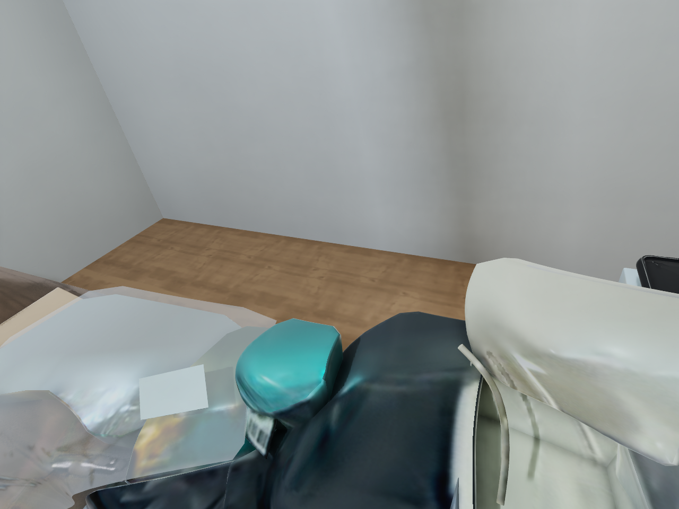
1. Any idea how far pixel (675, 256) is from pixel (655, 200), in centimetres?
22.5
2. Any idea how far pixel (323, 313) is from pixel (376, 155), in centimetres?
67.7
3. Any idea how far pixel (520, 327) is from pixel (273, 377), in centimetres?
14.4
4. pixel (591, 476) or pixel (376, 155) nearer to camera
pixel (591, 476)
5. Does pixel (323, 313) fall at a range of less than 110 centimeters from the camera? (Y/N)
N.
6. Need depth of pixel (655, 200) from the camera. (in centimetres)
117.3
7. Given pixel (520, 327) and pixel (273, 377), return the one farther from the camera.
pixel (273, 377)
